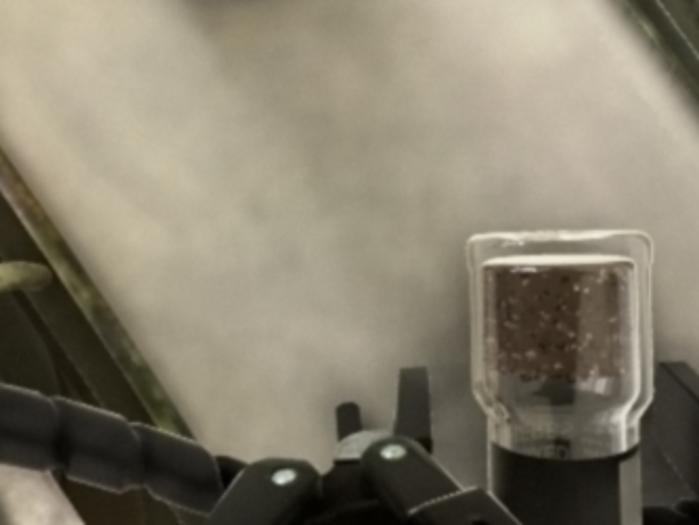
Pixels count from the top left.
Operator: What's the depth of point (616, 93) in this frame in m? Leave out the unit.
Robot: 0.163
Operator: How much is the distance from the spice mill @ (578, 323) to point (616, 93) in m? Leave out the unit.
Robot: 0.071
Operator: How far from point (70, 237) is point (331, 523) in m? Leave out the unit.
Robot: 0.128
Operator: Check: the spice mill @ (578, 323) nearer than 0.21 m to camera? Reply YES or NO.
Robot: YES.
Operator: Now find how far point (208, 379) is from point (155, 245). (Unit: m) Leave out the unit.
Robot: 0.041
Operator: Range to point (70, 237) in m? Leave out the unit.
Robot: 0.201
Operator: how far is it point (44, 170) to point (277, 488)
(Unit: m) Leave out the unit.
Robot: 0.133
